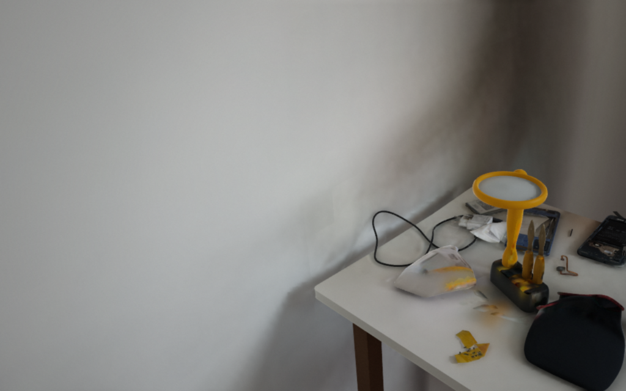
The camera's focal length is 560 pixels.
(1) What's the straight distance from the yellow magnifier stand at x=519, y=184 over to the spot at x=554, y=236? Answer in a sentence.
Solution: The distance of the yellow magnifier stand at x=519, y=184 from the spot at x=554, y=236 is about 28.0 cm.
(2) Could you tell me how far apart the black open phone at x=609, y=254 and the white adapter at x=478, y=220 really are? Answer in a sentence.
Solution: Between the black open phone at x=609, y=254 and the white adapter at x=478, y=220, the distance is 22.6 cm.
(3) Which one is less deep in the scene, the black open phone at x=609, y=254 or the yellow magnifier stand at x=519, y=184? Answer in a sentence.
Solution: Between the yellow magnifier stand at x=519, y=184 and the black open phone at x=609, y=254, the nearer to the camera turns out to be the yellow magnifier stand.
